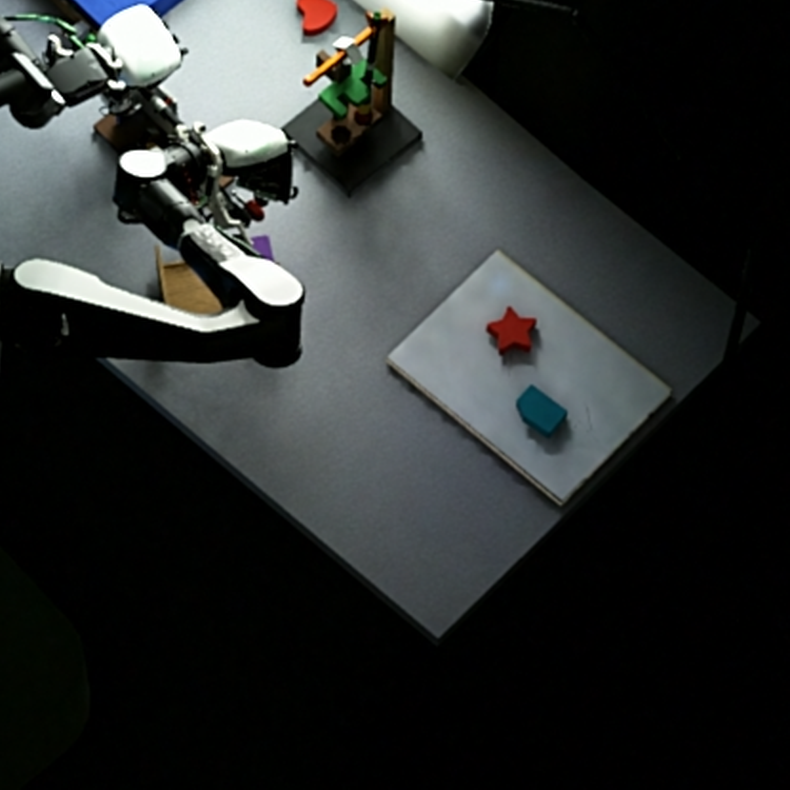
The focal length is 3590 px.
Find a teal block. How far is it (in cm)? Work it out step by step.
Position in the image: (532, 412)
Edges: (519, 397), (559, 427)
Apparent size = sqrt((559 - 519)^2 + (427 - 397)^2) = 50 px
Actual size ≈ 6.2 cm
Depth = focal length * actual size / apparent size = 3590 * 6.2 / 50 = 445.2 cm
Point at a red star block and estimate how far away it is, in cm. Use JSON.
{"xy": [511, 335], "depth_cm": 446.4}
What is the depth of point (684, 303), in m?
4.517
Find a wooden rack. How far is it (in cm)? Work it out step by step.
Position in the image: (341, 98)
Edges: (318, 95), (369, 98)
Apparent size = sqrt((369 - 318)^2 + (98 - 95)^2) = 51 px
Actual size ≈ 6.4 cm
Depth = focal length * actual size / apparent size = 3590 * 6.4 / 51 = 450.5 cm
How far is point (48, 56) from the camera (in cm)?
444.2
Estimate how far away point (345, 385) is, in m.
4.468
